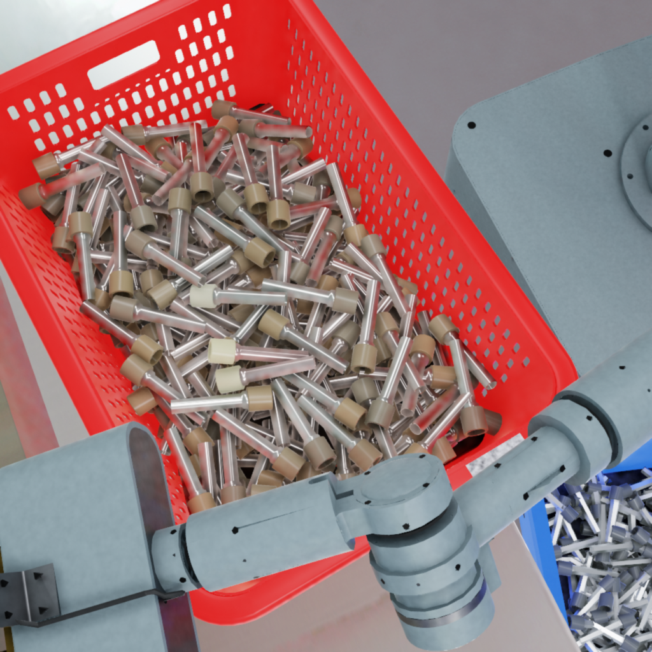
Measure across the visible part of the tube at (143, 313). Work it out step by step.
True size: about 8.6 cm
Edges: (110, 306), (204, 326)
Apparent size = sqrt((204 - 110)^2 + (326 - 306)^2) = 96 px
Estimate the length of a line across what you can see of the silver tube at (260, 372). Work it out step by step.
True size: about 8.7 cm
Edges: (216, 382), (315, 361)
Apparent size = sqrt((315 - 216)^2 + (382 - 361)^2) = 101 px
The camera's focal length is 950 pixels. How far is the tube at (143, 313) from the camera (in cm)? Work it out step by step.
Depth = focal length * true size / apparent size = 950 * 8.6 / 96 = 85.1 cm
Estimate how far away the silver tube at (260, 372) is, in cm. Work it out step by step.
Depth = focal length * true size / apparent size = 950 * 8.7 / 101 = 81.8 cm
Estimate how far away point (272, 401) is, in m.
0.82
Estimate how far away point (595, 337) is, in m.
1.28
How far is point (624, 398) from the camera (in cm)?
54.1
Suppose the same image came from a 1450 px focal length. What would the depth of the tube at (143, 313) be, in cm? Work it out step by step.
Depth = focal length * true size / apparent size = 1450 * 8.6 / 96 = 129.9 cm
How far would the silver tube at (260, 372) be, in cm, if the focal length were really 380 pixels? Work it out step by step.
Depth = focal length * true size / apparent size = 380 * 8.7 / 101 = 32.7 cm
